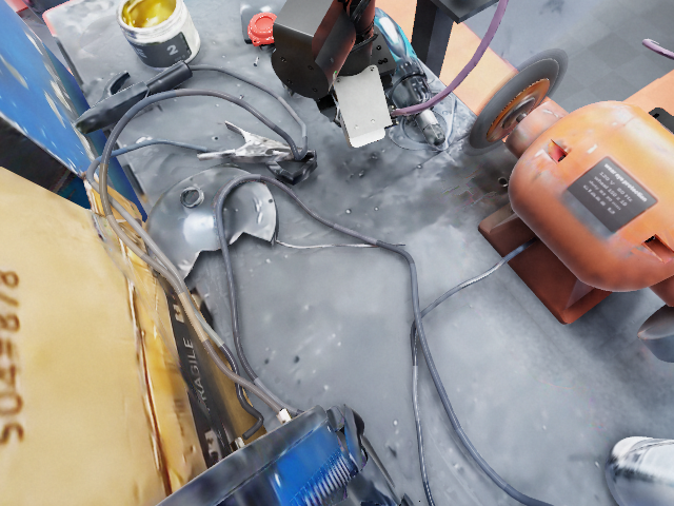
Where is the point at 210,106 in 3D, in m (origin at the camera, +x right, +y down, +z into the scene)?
(-0.202, -0.233, 0.601)

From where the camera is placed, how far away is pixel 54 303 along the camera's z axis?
31.5 cm

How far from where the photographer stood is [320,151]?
56.0cm

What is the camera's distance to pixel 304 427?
1.098ft

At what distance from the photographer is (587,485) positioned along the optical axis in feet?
1.299

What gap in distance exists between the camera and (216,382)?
20.59 inches

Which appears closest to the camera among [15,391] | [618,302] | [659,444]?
[15,391]

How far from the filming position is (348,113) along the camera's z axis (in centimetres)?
41.7

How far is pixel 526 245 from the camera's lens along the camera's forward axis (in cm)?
42.8

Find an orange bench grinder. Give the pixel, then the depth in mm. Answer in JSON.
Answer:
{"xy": [623, 177], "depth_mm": 313}

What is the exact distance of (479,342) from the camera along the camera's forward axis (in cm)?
45.2

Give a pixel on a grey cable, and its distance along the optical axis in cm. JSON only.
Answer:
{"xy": [243, 383], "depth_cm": 40.8}

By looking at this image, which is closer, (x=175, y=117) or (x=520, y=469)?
(x=520, y=469)

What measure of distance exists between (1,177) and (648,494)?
622mm

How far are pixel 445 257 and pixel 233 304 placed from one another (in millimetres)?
276

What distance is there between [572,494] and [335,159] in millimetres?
488

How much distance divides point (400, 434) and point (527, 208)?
0.279m

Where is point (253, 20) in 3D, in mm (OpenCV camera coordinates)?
(-138, -383, 622)

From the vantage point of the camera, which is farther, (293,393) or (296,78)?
(293,393)
